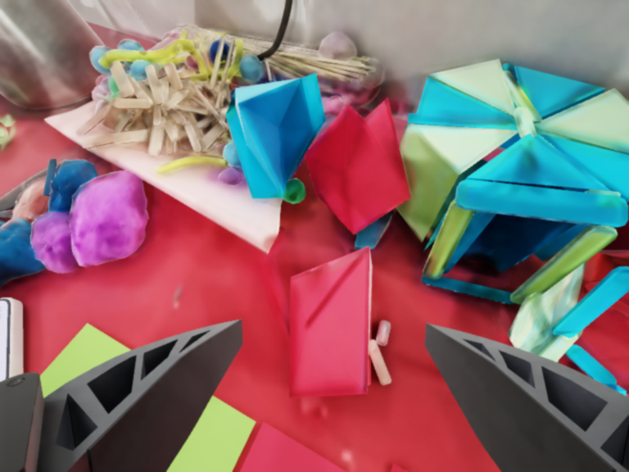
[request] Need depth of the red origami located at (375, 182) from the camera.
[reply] 8.0 inches.
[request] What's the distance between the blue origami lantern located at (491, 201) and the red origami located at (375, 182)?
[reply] 3.2 inches.
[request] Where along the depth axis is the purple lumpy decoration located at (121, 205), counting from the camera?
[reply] 9.2 inches.
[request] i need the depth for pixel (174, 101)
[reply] 10.4 inches.
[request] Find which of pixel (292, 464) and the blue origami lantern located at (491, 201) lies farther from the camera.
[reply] Pixel (292, 464).
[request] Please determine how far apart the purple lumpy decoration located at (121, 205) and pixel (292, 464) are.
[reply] 9.1 inches.
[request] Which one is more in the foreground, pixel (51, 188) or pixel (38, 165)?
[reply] Pixel (51, 188).
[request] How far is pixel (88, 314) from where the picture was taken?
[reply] 8.5 inches.
